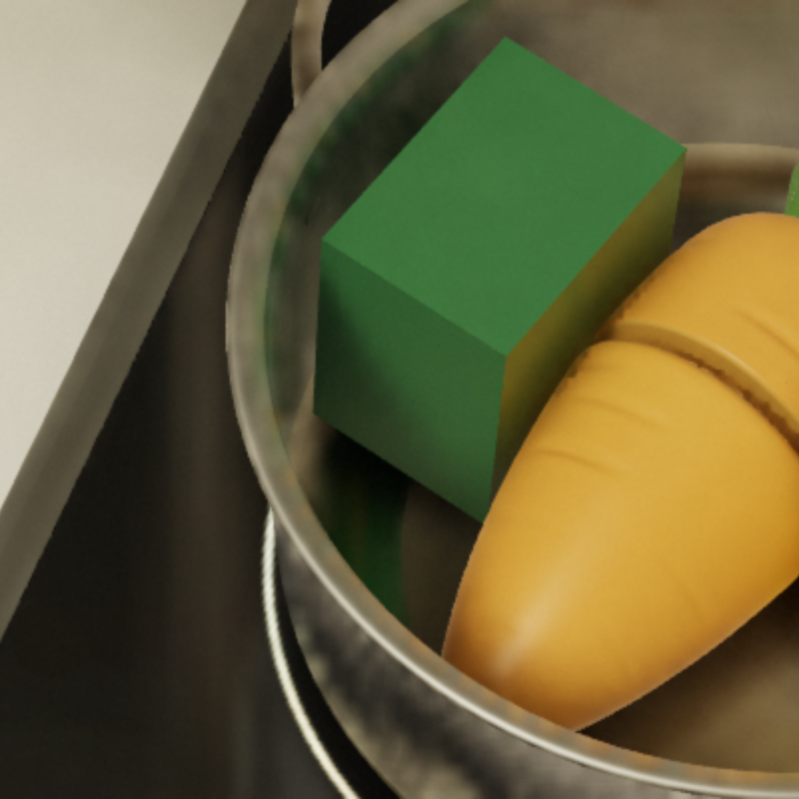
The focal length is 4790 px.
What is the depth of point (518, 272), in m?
0.548
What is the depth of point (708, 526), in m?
0.545
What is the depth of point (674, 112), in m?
0.598
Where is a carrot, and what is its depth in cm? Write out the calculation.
Position in the image: (580, 574)
Opposite edges: (505, 475), (748, 621)
Size in pixels = √((748 - 505)² + (621 - 475)²) = 283 px
Actual size ≈ 3.3 cm
Depth = focal length × actual size / size in pixels = 4790 × 3.3 / 283 = 55.9 cm
